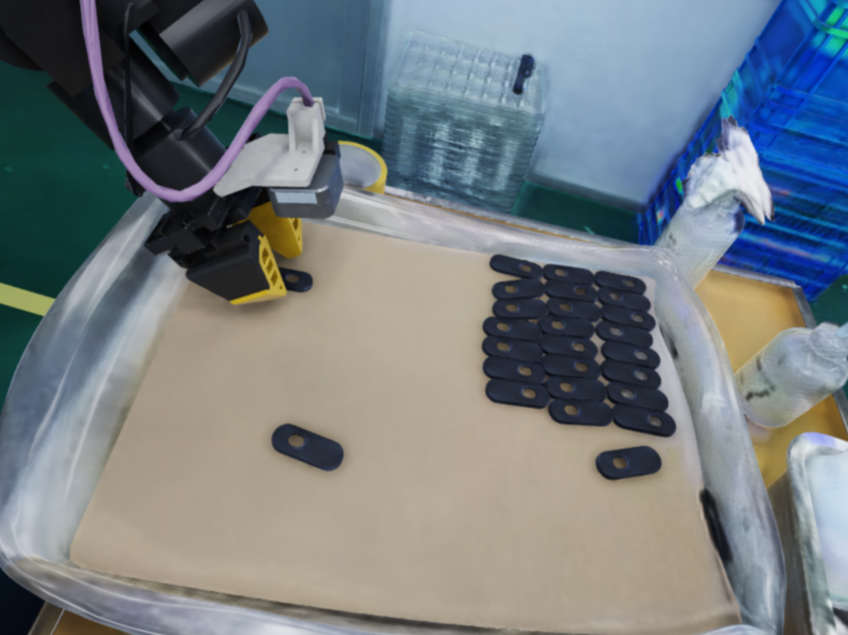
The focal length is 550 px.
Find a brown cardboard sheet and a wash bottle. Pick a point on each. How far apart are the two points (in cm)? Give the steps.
Brown cardboard sheet: at (455, 461), depth ≈ 37.5 cm
Wash bottle: at (816, 355), depth ≈ 45.1 cm
Gap in the image plane ≈ 30.9 cm
Depth gap = 45.1 − 37.5 = 7.6 cm
Straight-line distance = √(gap in the image plane² + depth gap²) = √(30.9² + 7.6²) = 31.8 cm
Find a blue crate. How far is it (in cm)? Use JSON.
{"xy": [817, 90], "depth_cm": 117.9}
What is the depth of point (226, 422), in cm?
36.9
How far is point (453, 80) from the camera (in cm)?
146.7
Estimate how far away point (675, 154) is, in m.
1.70
